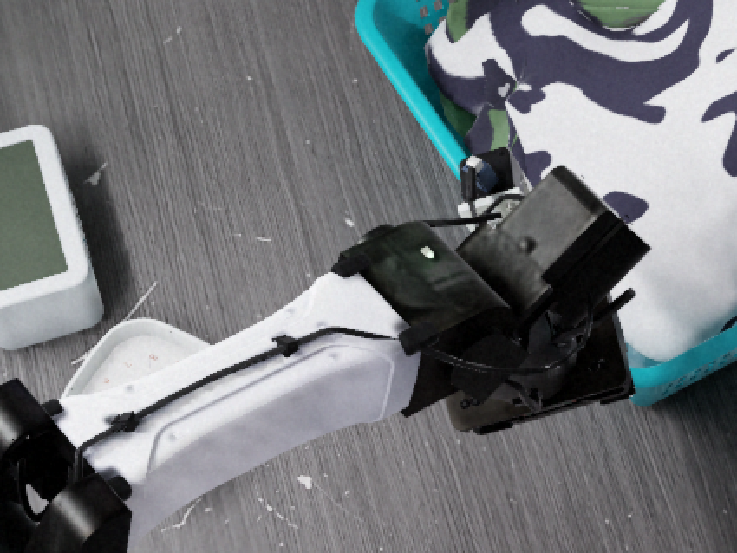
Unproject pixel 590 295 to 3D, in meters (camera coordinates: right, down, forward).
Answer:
(0.113, 0.010, 1.431)

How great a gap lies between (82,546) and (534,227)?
12.27 inches

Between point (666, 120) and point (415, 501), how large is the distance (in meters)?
0.28

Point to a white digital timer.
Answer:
[30,208]

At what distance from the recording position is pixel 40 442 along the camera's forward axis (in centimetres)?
128.3

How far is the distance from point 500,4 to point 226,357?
58.5cm

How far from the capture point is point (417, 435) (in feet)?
5.78

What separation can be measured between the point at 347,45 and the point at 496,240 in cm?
53.3

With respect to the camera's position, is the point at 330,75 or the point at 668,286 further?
the point at 330,75

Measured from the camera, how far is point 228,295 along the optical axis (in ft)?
6.01

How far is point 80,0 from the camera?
1978 mm

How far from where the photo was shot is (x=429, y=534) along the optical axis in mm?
1724

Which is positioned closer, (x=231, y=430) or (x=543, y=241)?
(x=231, y=430)

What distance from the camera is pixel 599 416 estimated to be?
175.6 cm

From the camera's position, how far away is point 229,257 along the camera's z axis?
72.79 inches

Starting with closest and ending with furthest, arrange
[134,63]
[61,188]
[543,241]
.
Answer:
[543,241] → [61,188] → [134,63]

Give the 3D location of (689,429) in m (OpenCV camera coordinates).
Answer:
(0.200, 0.095, 1.745)

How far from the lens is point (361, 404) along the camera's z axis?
135.1 cm
